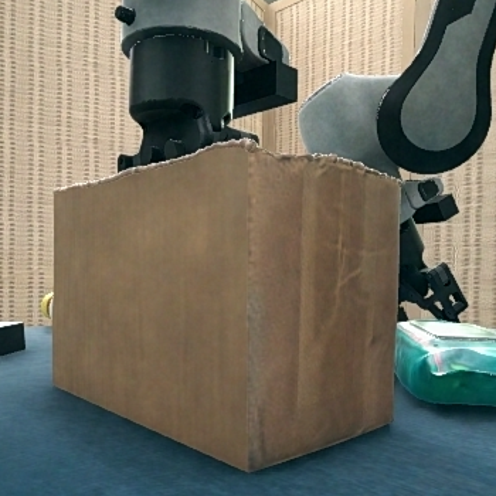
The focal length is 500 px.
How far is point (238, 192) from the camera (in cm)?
24.1
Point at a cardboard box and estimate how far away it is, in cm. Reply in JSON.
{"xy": [193, 282], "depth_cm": 26.6}
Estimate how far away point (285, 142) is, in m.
1.687
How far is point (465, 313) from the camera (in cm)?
125.6
